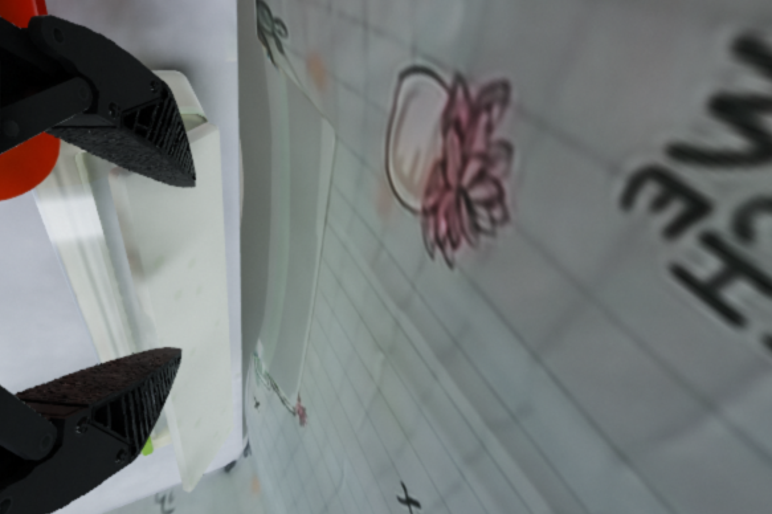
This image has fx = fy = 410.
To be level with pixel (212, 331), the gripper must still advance 103mm.
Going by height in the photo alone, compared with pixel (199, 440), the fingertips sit higher.
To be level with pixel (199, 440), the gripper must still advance 156mm.
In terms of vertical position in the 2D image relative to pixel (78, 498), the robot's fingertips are further up.
